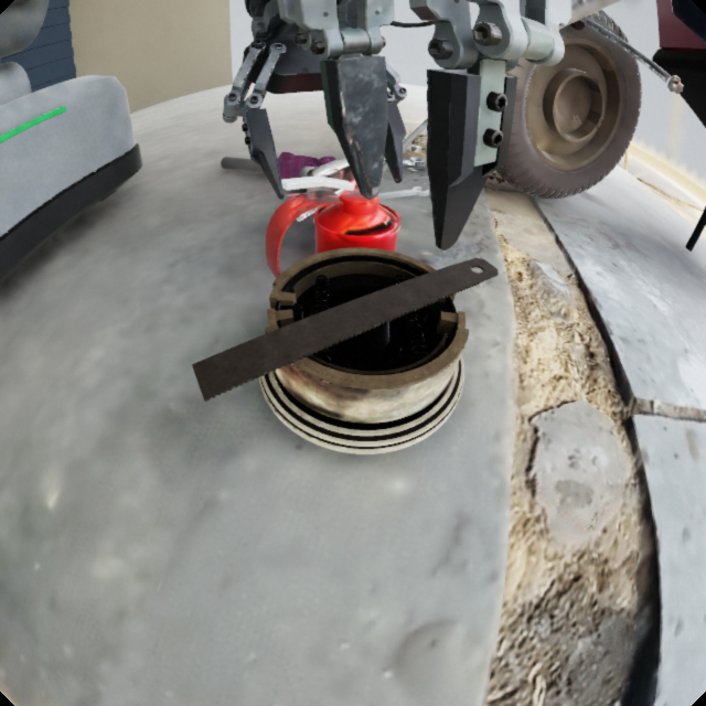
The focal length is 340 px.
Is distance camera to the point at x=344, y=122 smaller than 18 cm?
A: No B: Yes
B: Yes
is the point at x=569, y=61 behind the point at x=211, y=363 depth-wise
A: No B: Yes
B: Yes
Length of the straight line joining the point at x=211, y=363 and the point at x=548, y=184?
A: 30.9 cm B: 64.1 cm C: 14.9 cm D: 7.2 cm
B: 64.1 cm
